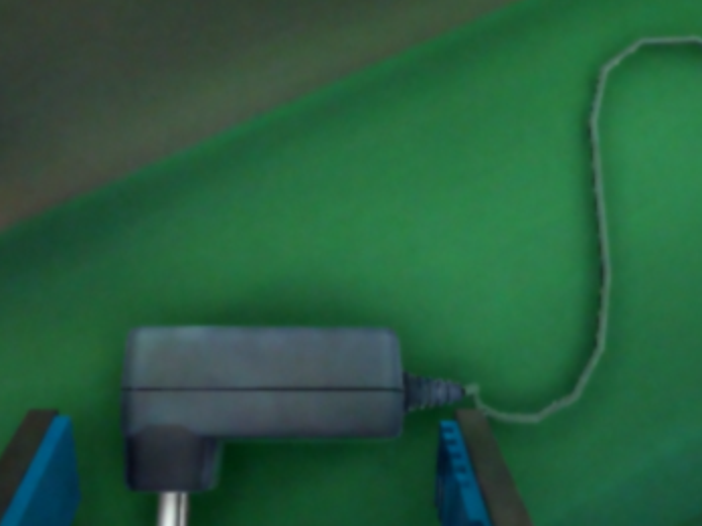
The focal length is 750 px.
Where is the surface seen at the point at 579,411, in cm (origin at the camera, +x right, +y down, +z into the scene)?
(5.9, 3.8, 20.3)

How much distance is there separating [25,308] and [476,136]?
135mm

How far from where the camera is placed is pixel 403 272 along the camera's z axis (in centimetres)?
20.9

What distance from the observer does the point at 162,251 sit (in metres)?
0.205

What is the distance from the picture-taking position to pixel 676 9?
0.236 m

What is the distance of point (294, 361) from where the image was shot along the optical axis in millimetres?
166

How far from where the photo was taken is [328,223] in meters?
0.210

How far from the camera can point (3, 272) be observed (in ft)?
0.657

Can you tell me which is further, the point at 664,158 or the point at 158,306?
the point at 664,158

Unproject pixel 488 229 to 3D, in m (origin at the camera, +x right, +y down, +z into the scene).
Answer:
(0.038, -0.009, 0.213)

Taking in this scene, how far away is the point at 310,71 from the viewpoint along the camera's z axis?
222 mm

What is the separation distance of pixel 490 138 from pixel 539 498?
3.86 inches

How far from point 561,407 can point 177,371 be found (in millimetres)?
99

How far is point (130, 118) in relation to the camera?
21.4cm

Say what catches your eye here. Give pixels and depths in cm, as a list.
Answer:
- power adapter (330, 391): 16.5 cm

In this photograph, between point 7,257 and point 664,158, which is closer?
point 7,257

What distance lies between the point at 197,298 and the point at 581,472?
109mm
